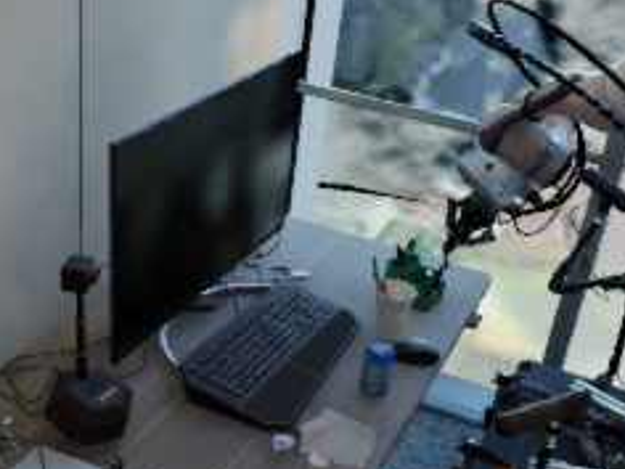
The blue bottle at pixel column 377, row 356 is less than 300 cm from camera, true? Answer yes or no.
yes
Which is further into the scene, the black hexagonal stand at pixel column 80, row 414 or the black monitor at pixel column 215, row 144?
the black monitor
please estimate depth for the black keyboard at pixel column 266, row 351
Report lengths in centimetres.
198 cm
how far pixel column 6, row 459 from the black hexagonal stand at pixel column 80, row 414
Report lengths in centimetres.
15 cm
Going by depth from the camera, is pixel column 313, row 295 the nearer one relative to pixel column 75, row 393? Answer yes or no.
no
